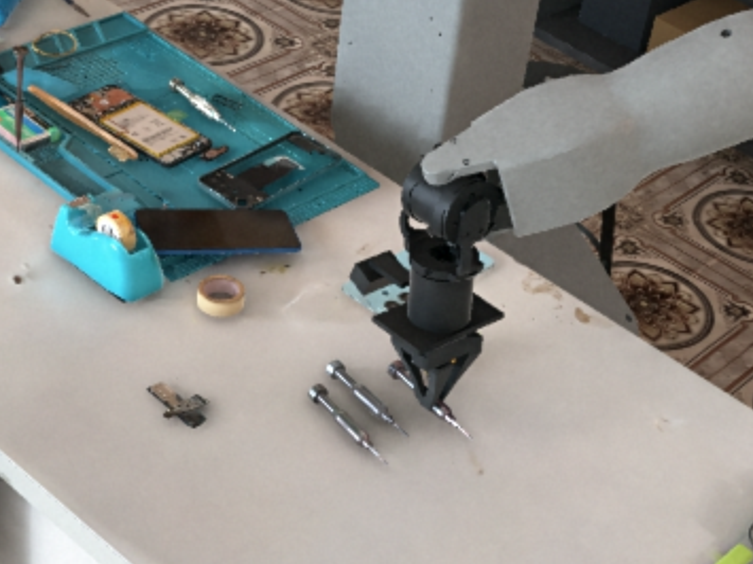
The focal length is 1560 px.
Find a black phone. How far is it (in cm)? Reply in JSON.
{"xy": [185, 238], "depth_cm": 159.8}
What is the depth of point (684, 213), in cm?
320.9
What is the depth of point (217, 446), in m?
1.406
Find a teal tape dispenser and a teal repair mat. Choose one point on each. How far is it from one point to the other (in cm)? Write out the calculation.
Teal tape dispenser: at (83, 234), depth ≈ 154.4 cm
Teal repair mat: at (134, 181), depth ≈ 169.3 cm
Difference across the image ≈ 7.2 cm
Depth difference = 169.3 − 154.4 = 14.9 cm
Straight-line distance = √(difference across the image² + depth difference²) = √(7.2² + 14.9²) = 16.5 cm
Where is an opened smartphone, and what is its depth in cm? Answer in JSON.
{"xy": [98, 104], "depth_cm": 178.1}
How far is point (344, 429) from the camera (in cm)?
143.6
